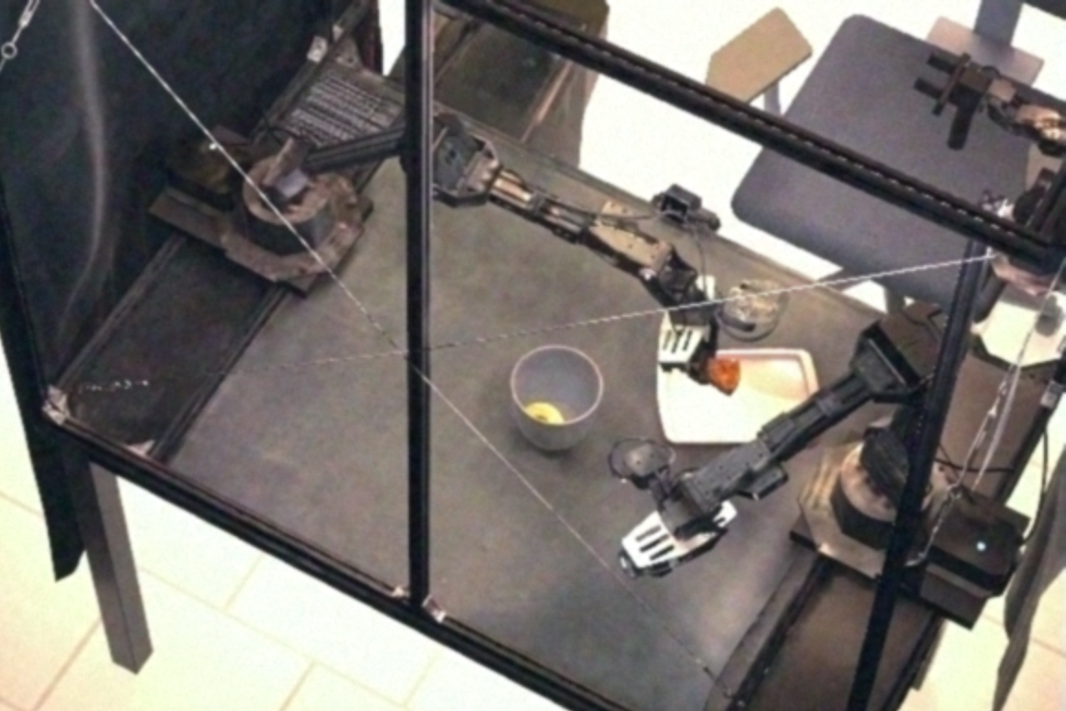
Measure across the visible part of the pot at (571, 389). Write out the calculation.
Physical size ≈ 14.0 cm
Edge pixels: (556, 346), (556, 448)
Size in the image = 448 − 346 = 102 px
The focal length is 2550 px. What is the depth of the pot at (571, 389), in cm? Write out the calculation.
Depth = focal length × physical size / size in the image = 2550 × 14.0 / 102 = 350.0 cm
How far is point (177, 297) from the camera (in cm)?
364.6
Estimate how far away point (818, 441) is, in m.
3.53
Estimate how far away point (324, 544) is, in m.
3.44
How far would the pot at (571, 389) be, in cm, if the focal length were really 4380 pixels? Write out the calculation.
Depth = focal length × physical size / size in the image = 4380 × 14.0 / 102 = 601.2 cm
